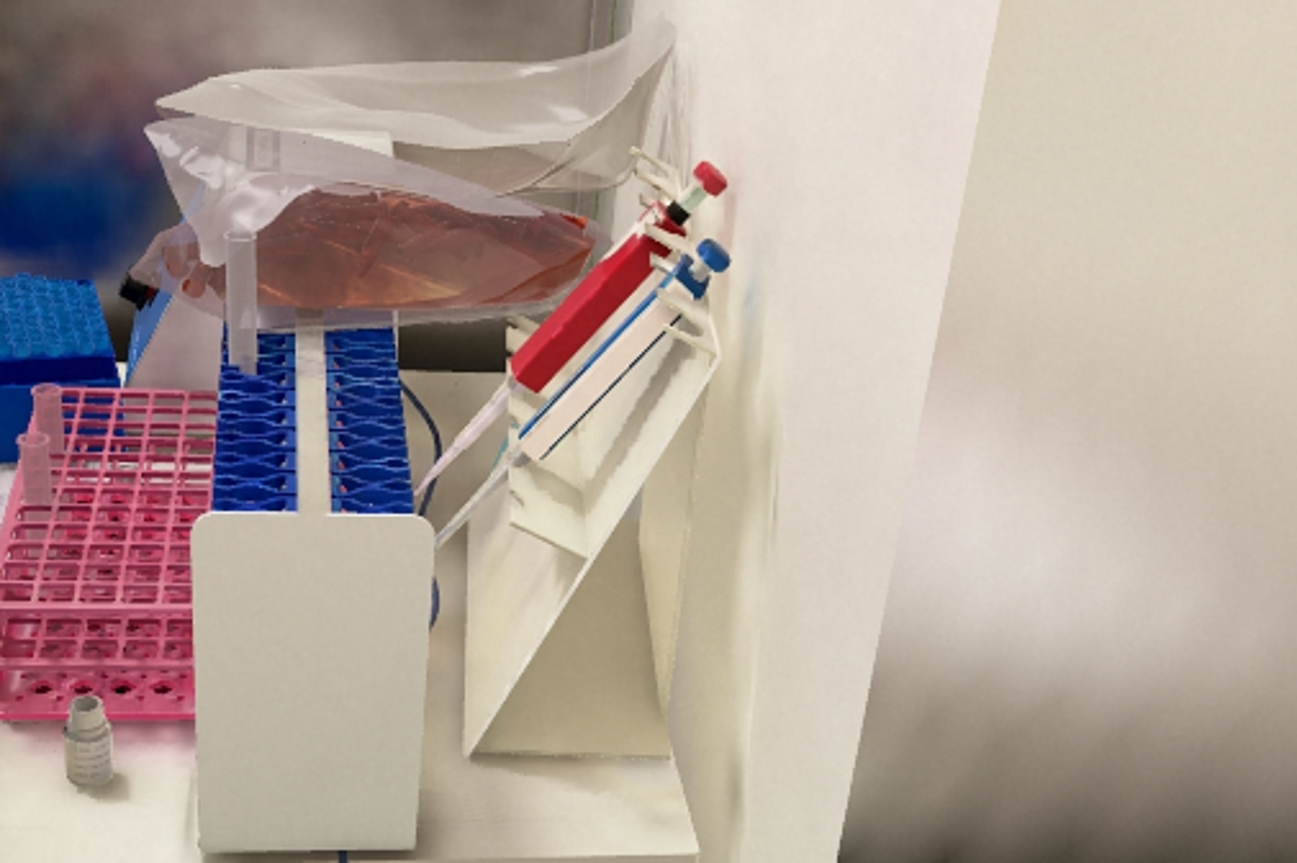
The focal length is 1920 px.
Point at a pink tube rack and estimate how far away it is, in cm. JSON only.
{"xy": [16, 604], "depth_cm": 92.0}
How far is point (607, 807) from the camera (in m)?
0.940
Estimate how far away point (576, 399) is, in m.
0.915
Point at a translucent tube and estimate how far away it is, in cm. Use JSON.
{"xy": [37, 440], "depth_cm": 100.1}
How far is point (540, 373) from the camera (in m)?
1.006
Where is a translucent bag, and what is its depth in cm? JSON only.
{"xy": [455, 150], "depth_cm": 102.4}
